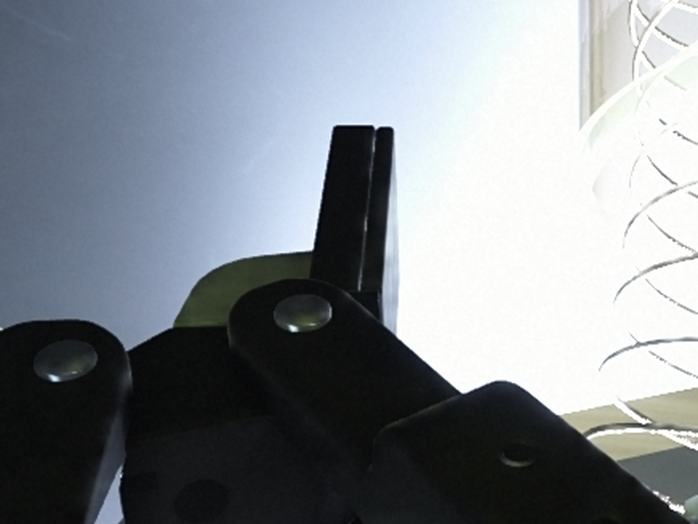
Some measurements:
Measured from the camera, the surface at (125,21) is 24.4 centimeters away.
Of the surface at (465,327) and the surface at (24,135), the camera is closer to the surface at (24,135).
The picture puts the surface at (450,32) at a depth of 24.1 centimeters.
In this photo, of the surface at (37,348) and the surface at (252,109), the one closer to the camera is the surface at (37,348).
